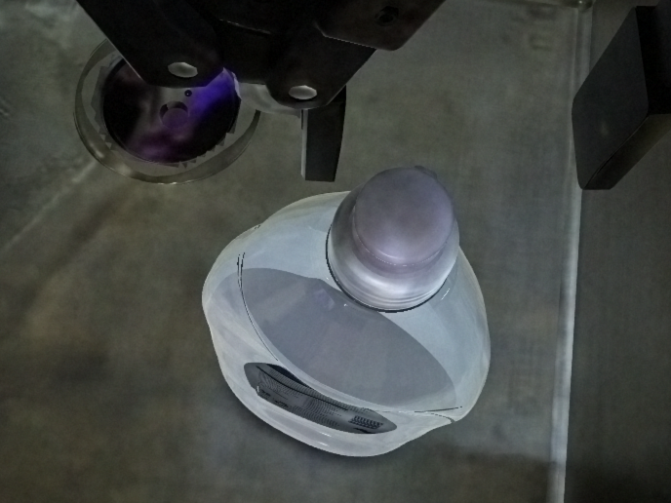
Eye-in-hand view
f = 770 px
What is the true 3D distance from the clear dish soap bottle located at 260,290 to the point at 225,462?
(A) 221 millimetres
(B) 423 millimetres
A
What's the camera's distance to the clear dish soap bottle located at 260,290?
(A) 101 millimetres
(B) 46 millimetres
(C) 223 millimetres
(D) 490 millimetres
C
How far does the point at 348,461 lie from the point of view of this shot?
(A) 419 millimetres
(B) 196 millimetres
A
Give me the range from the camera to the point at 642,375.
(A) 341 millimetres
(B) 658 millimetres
A
